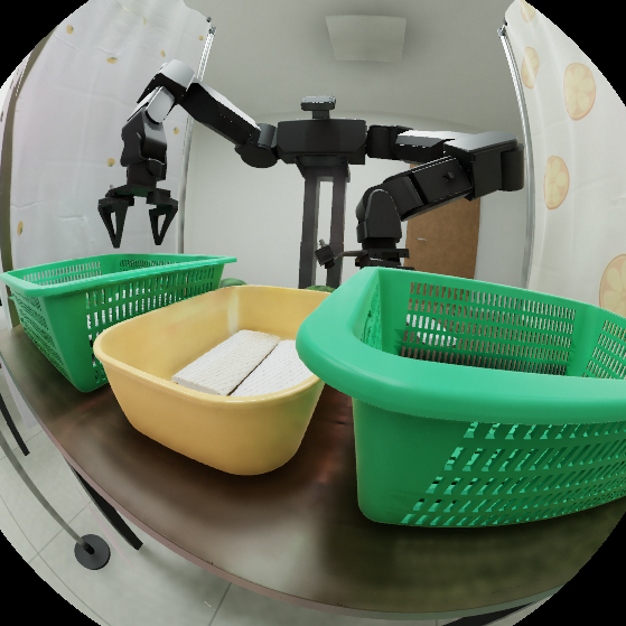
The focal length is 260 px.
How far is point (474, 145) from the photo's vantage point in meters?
0.33

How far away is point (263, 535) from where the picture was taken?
0.09 m

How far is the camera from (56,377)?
0.557 feet

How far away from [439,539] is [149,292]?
0.29 m

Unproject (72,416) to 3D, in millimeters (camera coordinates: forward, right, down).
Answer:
(133, -192, 84)

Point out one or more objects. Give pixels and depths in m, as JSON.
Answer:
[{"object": "green basket", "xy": [43, 306], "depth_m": 0.122}]

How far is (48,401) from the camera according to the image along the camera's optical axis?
13.6 cm

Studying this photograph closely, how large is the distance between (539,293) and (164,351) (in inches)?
16.23

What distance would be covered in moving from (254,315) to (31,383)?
0.29 metres

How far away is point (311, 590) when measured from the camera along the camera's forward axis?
0.211ft

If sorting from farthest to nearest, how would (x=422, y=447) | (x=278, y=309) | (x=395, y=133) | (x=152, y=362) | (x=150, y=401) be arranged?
(x=395, y=133), (x=278, y=309), (x=152, y=362), (x=150, y=401), (x=422, y=447)

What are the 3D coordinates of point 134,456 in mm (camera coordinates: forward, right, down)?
(122, -113, 93)

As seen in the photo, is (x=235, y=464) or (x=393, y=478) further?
(x=235, y=464)

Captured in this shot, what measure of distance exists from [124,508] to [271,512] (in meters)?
0.08

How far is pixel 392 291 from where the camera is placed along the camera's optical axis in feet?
0.92

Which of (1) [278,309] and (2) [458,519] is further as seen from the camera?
(1) [278,309]

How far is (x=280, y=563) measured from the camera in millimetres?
77

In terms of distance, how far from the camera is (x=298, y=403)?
11.6 centimetres
